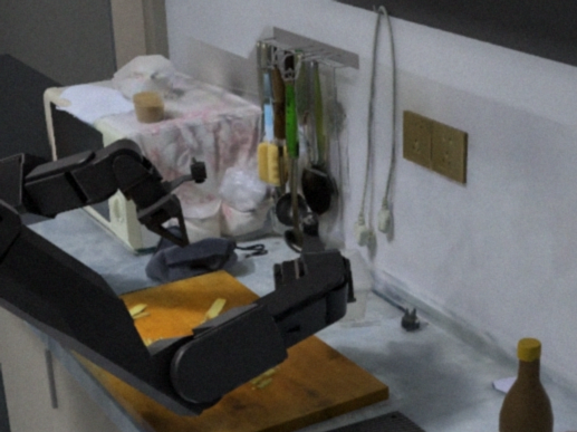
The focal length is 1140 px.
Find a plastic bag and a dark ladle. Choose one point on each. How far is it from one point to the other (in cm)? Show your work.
Plastic bag: pixel (243, 190), depth ≈ 233.4 cm
Dark ladle: pixel (296, 245), depth ≈ 224.0 cm
Gap in the image plane ≈ 16.0 cm
Depth gap = 233.4 − 224.0 = 9.4 cm
Total distance = √(gap in the image plane² + depth gap²) = √(16.0² + 9.4²) = 18.6 cm
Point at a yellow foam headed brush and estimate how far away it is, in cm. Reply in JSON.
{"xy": [269, 176], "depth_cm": 223.2}
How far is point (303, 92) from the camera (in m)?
2.21
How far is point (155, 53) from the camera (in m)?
2.77
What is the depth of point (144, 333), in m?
1.97
